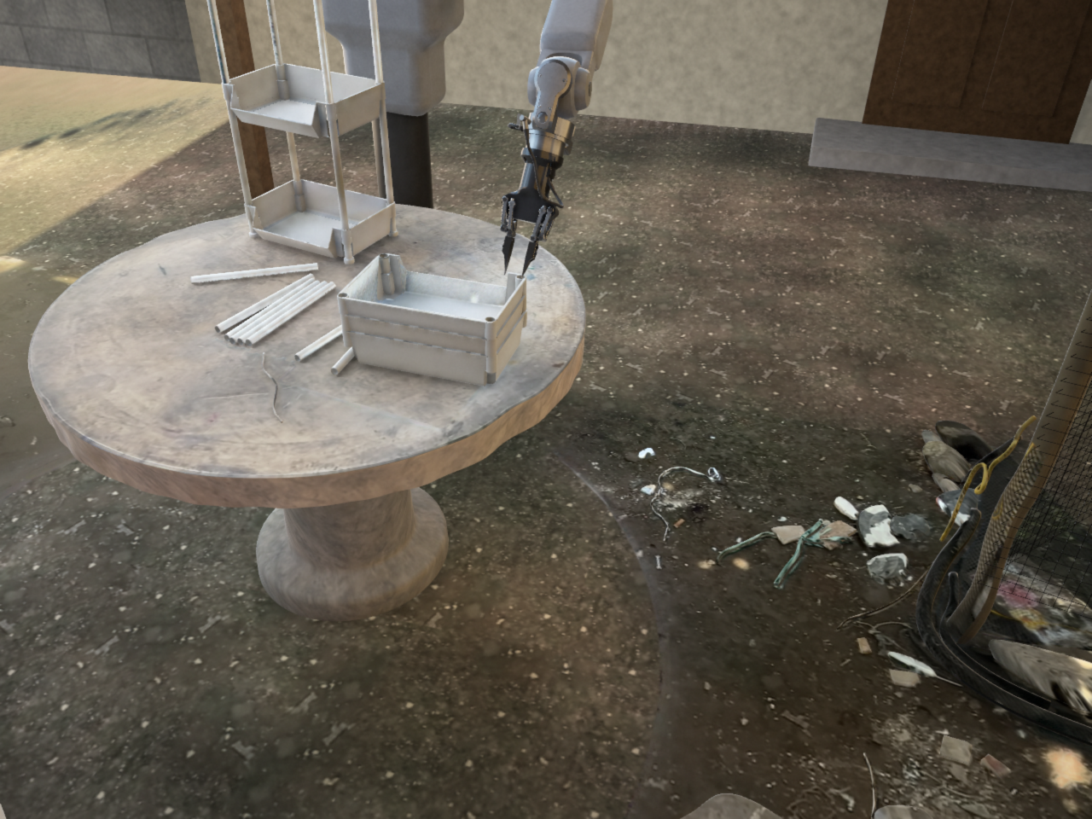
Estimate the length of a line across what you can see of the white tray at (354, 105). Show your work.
Real span: about 30.5 cm
Edge pixels: (221, 86), (379, 114)
Span in pixels = sqrt((379 - 221)^2 + (114 - 86)^2) = 160 px
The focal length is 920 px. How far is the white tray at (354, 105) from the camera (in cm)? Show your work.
Distance = focal length * real span / span in pixels = 920 * 30.5 / 160 = 175.4 cm
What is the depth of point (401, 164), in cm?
211.8
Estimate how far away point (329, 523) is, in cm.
185.7
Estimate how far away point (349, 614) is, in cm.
190.3
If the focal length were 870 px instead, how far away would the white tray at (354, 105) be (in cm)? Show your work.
Distance = focal length * real span / span in pixels = 870 * 30.5 / 160 = 165.8 cm
